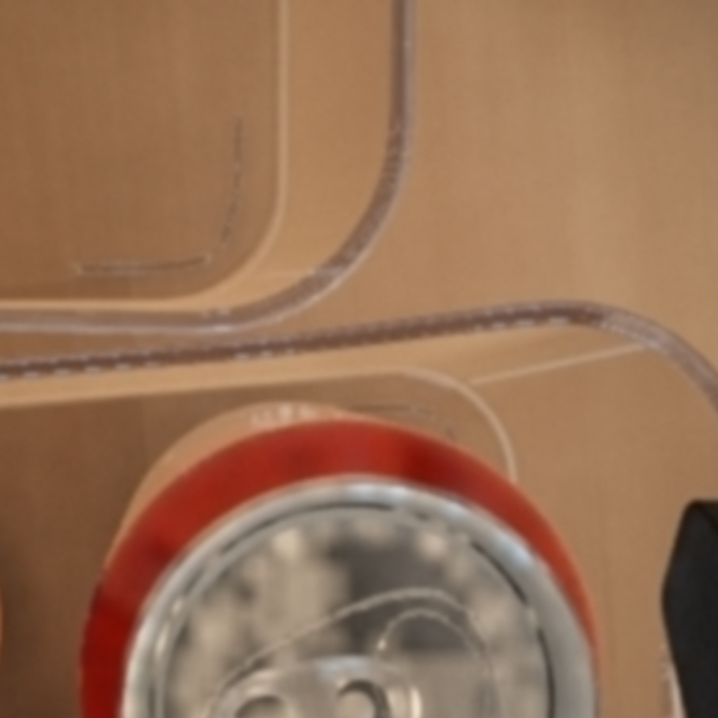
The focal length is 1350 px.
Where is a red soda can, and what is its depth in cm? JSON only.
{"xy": [265, 602], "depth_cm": 15.5}
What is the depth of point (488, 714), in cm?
15.5
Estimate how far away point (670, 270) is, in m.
0.27
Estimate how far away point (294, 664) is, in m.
0.15
